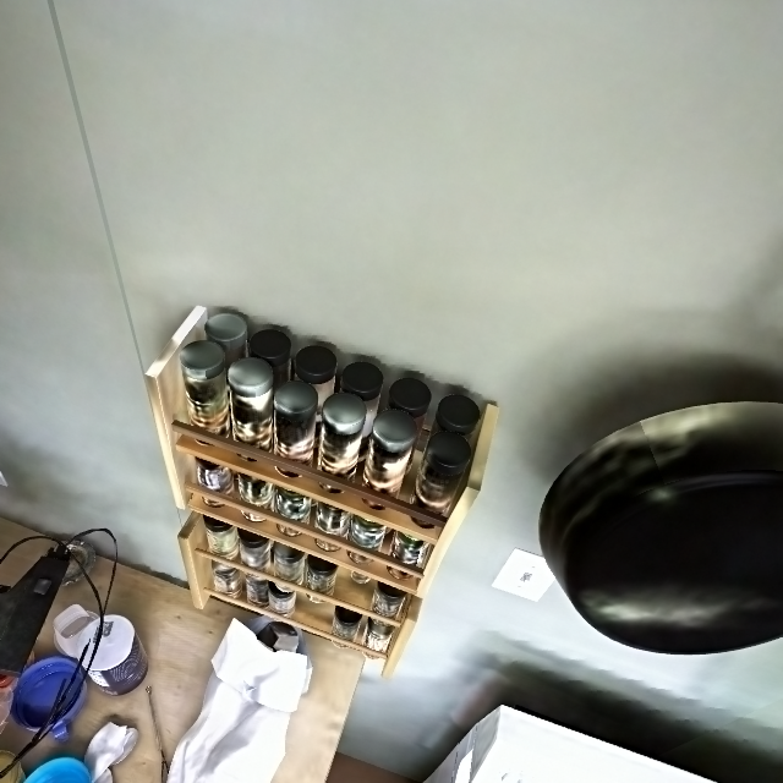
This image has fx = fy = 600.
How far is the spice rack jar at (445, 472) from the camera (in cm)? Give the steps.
Physical size ≈ 3.9 cm
Edge pixels: (420, 463), (460, 478)
Size in the image = √((460 - 420)² + (478 - 463)²) = 43 px
Depth = focal length × physical size / size in the image = 600 × 3.9 / 43 = 54.4 cm
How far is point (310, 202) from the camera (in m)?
0.498
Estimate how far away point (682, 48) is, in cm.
35.5
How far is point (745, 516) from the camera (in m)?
0.412
